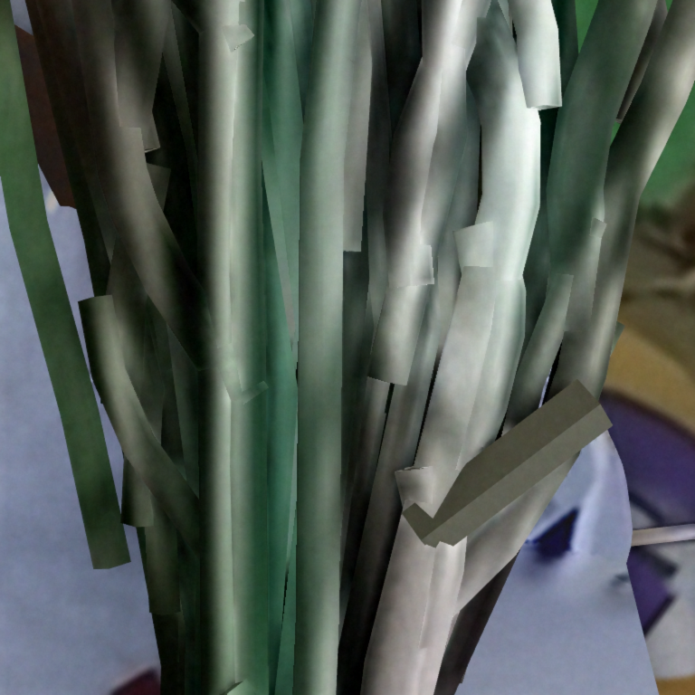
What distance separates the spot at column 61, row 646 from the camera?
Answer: About 19.0 cm.
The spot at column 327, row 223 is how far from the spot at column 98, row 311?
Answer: About 2.1 cm.
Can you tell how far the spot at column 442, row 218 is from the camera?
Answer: About 6.7 cm.
